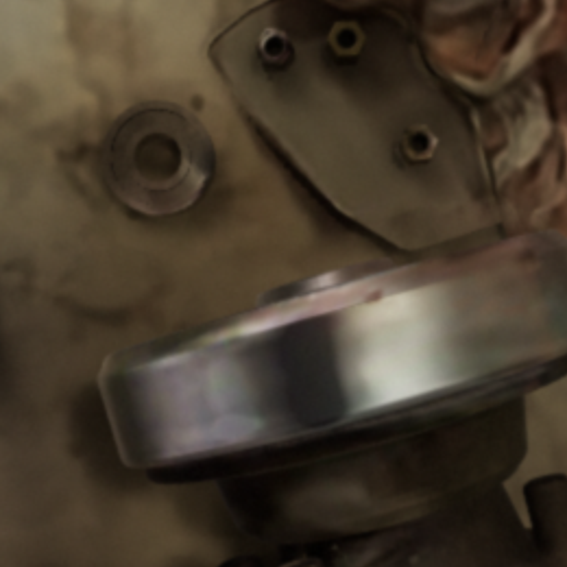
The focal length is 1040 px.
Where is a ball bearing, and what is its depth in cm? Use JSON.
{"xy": [149, 125], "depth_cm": 32.4}
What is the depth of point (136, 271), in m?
0.338
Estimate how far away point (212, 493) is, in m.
0.346
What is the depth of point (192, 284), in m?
0.339
